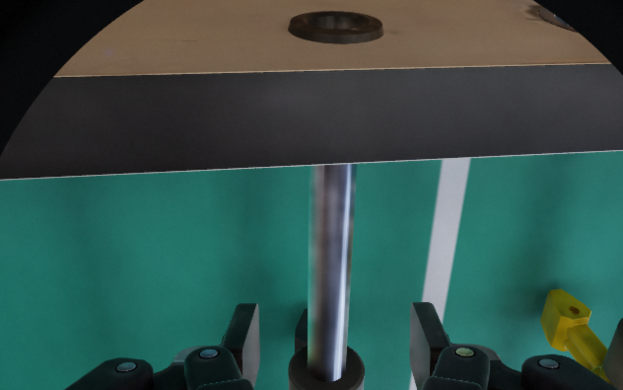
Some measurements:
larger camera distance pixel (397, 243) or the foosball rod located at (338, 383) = pixel (397, 243)
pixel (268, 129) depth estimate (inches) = 5.6
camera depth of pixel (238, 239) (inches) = 11.4
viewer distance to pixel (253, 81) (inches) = 5.3
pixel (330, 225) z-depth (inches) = 7.4
